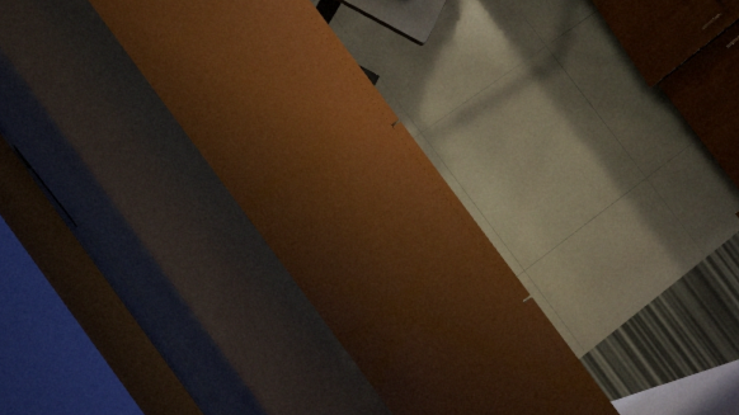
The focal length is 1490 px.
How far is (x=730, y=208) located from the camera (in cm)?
549.7

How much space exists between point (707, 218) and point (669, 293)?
333 mm

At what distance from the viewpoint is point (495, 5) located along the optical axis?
5.48 m

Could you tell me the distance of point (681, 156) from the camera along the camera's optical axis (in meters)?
5.50

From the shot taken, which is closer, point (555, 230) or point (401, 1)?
point (401, 1)

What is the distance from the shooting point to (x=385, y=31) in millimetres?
5347

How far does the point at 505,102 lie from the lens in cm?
538.9

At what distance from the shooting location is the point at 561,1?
5.55 m

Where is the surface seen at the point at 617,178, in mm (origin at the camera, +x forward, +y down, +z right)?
(5419, -106, 903)

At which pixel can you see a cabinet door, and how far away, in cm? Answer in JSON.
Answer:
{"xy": [738, 67], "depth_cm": 501.5}

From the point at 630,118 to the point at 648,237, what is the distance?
1.485ft

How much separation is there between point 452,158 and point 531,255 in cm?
44.4

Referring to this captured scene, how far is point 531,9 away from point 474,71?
34.8 cm

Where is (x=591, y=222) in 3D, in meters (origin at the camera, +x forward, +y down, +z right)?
(5.349, 0.055, 0.796)

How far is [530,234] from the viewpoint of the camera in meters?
5.28

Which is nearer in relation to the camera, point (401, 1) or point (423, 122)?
point (401, 1)

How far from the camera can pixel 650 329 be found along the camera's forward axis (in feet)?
17.39
